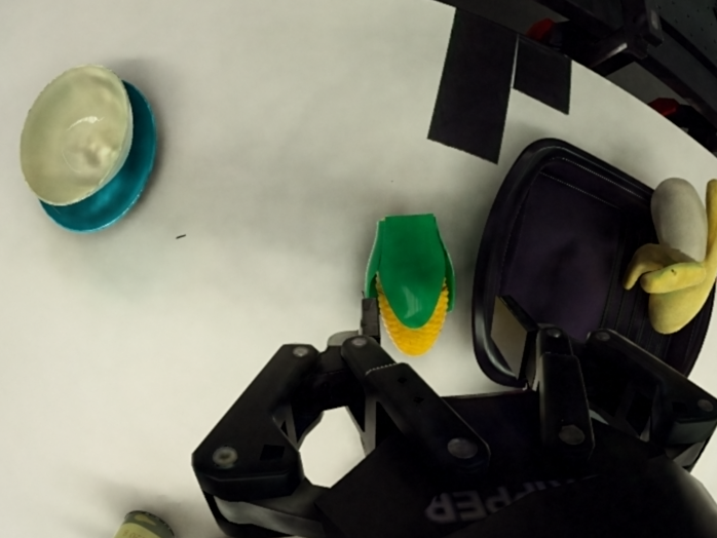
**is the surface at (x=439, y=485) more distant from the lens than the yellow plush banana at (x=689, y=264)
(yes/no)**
No.

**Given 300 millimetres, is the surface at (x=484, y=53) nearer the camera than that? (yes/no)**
Yes.

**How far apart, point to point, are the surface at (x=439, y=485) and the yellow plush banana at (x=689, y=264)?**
222 millimetres.

